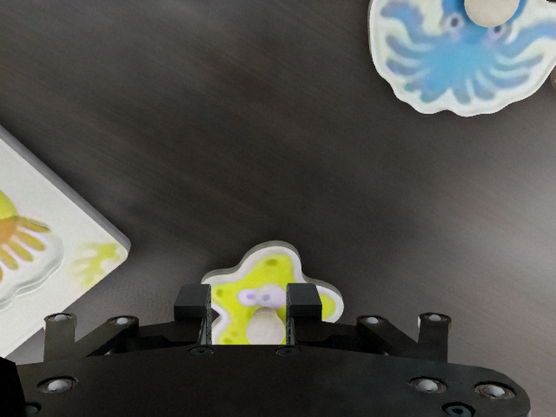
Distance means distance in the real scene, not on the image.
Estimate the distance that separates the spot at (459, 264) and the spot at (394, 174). ~41 millimetres.
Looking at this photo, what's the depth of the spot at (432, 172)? ~186 millimetres.
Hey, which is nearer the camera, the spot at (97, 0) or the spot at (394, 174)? The spot at (97, 0).
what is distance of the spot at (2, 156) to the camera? ~172 millimetres.
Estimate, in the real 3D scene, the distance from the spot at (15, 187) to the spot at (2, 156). ~10 millimetres.
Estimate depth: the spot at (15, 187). ~177 millimetres.
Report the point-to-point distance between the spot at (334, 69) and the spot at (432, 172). ~45 millimetres.
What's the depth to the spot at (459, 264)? ~203 millimetres.
